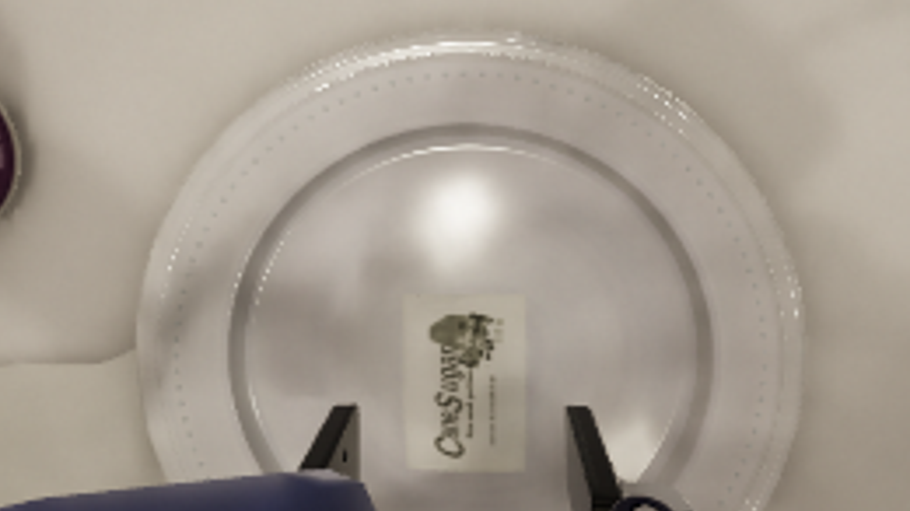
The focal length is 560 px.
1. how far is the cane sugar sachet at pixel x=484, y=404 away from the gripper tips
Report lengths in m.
0.023 meters
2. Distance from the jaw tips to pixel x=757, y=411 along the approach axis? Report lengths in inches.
0.6 inches
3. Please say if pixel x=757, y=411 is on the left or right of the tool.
Right
